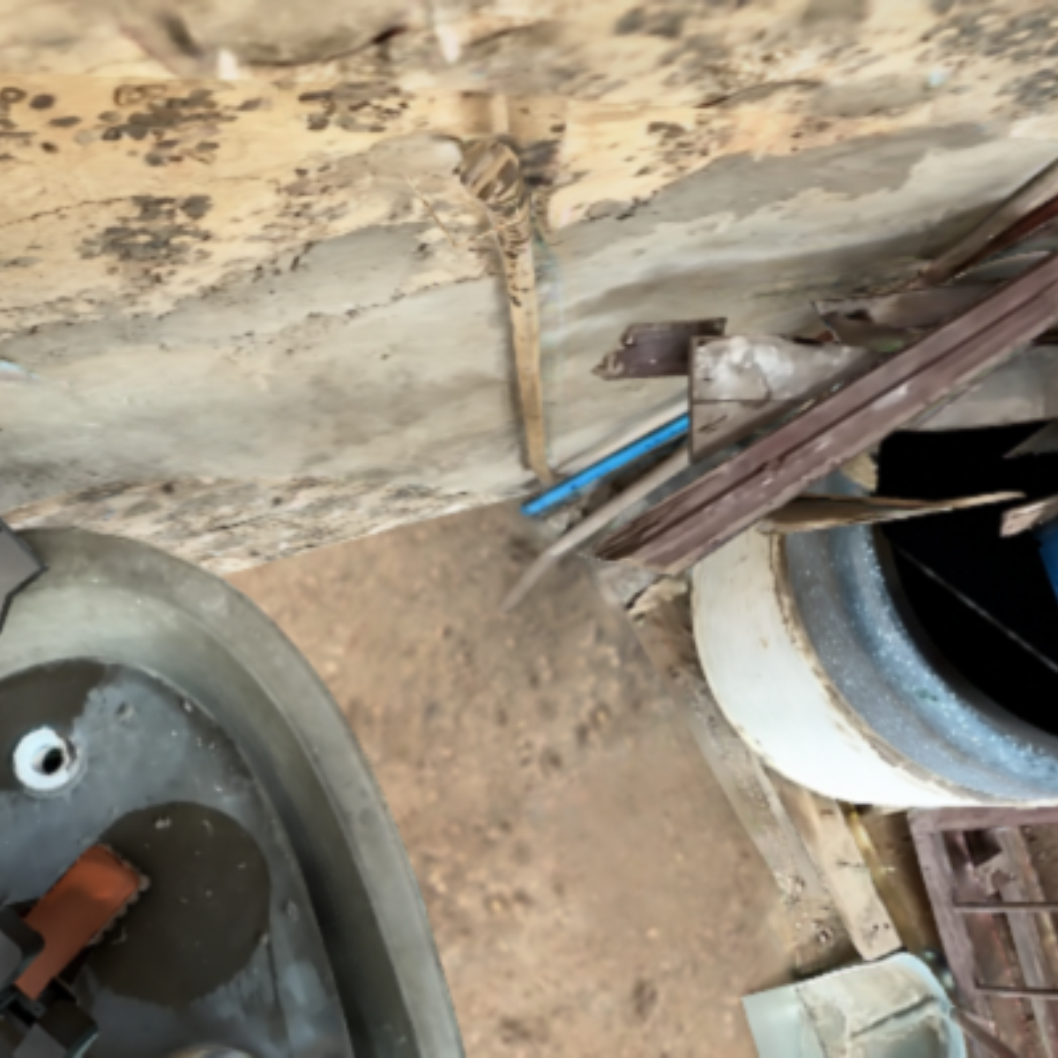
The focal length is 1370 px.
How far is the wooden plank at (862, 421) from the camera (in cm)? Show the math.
True size ≈ 5.8 cm
Opposite edges: (840, 386), (875, 441)
Size in pixels = sqrt((875 - 840)^2 + (441 - 386)^2) = 65 px
Depth = focal length * true size / size in pixels = 1370 * 5.8 / 65 = 122.2 cm
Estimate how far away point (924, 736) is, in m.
1.357
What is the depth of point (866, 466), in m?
1.311
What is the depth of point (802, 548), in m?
1.430
